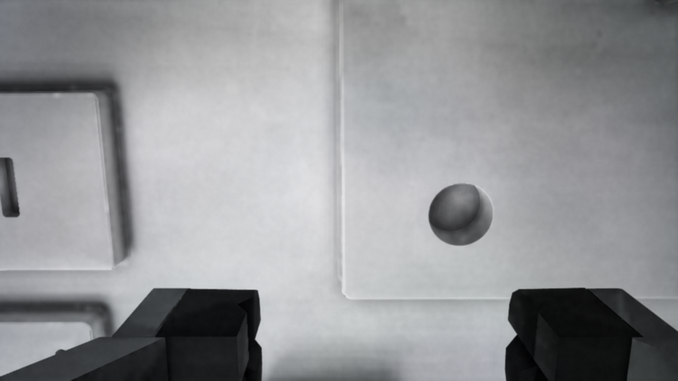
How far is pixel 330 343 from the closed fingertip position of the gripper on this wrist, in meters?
0.09

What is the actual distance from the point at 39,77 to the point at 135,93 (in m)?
0.03

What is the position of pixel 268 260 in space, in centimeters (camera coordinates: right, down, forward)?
(-2.1, 2.1, 15.9)

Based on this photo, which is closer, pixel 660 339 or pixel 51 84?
pixel 660 339

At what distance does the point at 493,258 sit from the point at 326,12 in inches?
3.15

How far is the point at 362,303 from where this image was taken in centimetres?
16.1

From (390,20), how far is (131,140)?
7.9cm

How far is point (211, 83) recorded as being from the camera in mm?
149

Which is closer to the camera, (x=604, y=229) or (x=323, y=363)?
(x=604, y=229)

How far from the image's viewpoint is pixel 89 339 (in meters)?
0.16

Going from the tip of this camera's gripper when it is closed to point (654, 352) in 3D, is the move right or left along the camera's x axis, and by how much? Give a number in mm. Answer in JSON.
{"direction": "right", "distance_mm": 28}

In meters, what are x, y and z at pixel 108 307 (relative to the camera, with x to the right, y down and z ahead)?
(-0.070, 0.035, 0.162)

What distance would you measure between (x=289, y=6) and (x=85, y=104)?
6.0cm

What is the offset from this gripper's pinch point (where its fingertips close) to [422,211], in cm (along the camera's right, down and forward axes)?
(1.5, -1.6, 6.0)

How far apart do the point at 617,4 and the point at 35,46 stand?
15.2 cm

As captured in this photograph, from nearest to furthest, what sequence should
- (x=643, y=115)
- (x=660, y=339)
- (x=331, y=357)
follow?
1. (x=660, y=339)
2. (x=643, y=115)
3. (x=331, y=357)

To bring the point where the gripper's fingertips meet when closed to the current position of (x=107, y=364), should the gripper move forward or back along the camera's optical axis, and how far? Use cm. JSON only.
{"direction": "back", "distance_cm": 2.7}

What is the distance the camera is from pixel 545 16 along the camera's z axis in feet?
0.43

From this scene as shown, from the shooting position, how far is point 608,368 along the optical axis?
6.2 cm

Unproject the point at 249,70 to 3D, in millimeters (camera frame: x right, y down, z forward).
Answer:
(-25, -33, 148)

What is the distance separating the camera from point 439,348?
16.4 centimetres

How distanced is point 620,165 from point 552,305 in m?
0.09

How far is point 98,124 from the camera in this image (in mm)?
143

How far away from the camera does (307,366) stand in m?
0.17

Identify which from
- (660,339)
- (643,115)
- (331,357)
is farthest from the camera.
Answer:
(331,357)

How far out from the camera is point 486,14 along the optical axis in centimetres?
13.1

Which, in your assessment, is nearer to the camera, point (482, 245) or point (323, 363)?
point (482, 245)
